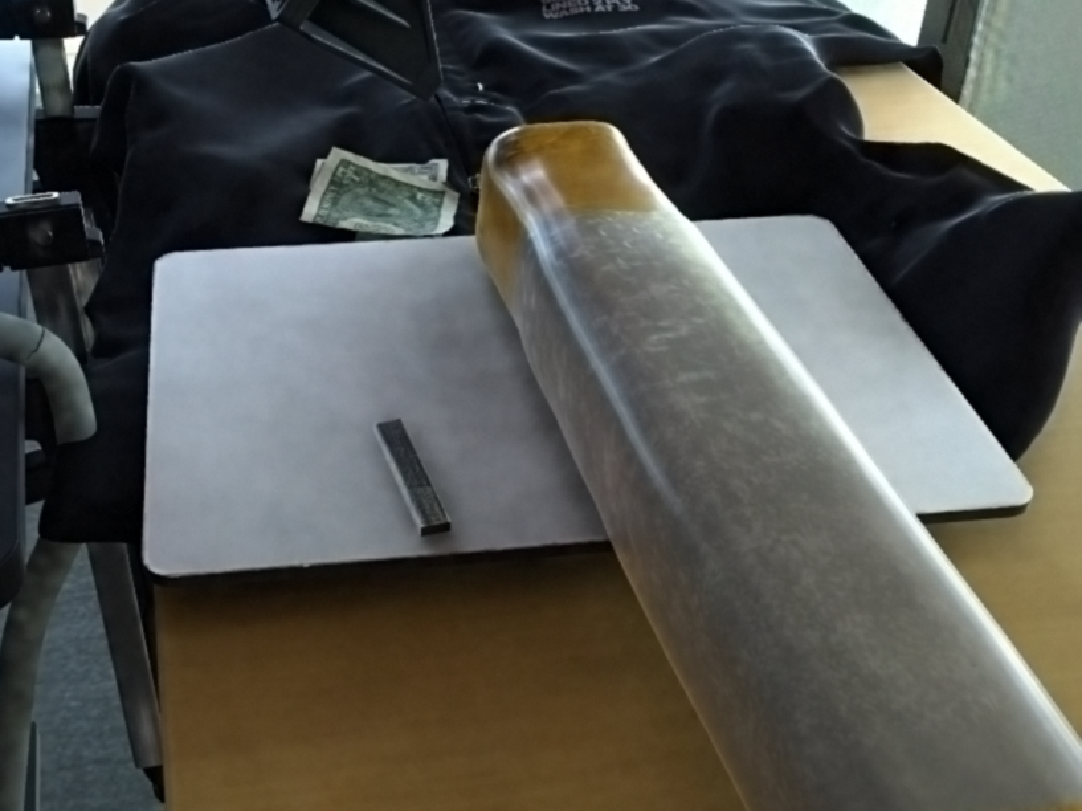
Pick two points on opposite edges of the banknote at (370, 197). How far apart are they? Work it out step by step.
Physical span ~ 6.9 cm
Edge pixels: (311, 191), (456, 206)
Span in the image = sqrt((456 - 311)**2 + (206 - 191)**2) = 146 px
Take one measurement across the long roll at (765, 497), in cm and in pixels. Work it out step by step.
Physical span ~ 7.7 cm
Edge pixels: (635, 592), (855, 433)
Span in the image = sqrt((855 - 635)**2 + (592 - 433)**2) = 271 px
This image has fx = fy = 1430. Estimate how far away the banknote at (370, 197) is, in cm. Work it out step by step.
Depth = focal length * physical span / span in the image = 1430 * 6.9 / 146 = 67.6 cm
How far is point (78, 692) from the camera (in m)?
1.37
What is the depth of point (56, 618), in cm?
145.8
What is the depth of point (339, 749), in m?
0.41
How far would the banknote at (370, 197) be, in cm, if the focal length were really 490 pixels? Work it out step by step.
Depth = focal length * physical span / span in the image = 490 * 6.9 / 146 = 23.2 cm
